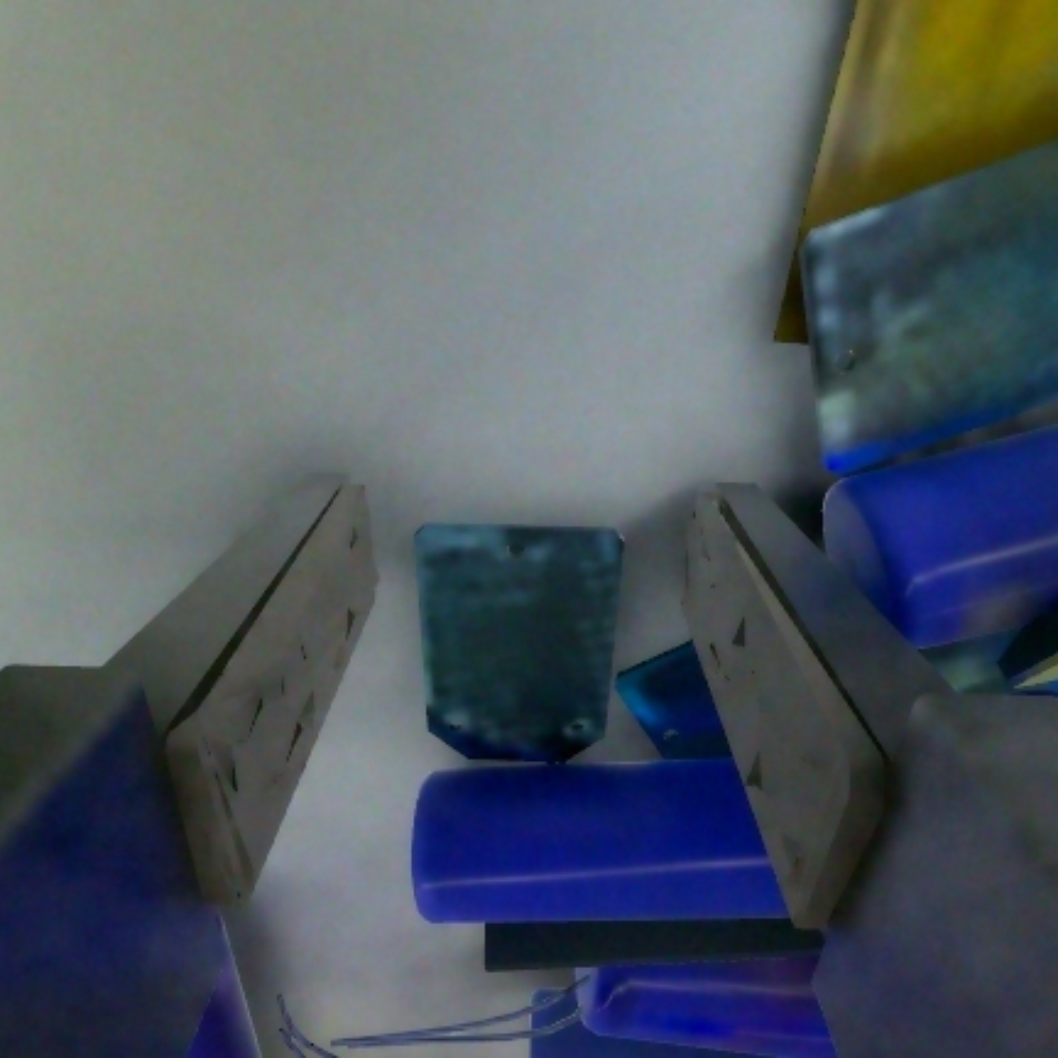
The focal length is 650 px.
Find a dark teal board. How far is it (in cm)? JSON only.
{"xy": [554, 620], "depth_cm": 8.0}
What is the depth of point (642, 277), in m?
0.065
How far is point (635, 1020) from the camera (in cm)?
8.4
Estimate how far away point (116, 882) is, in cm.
3.2
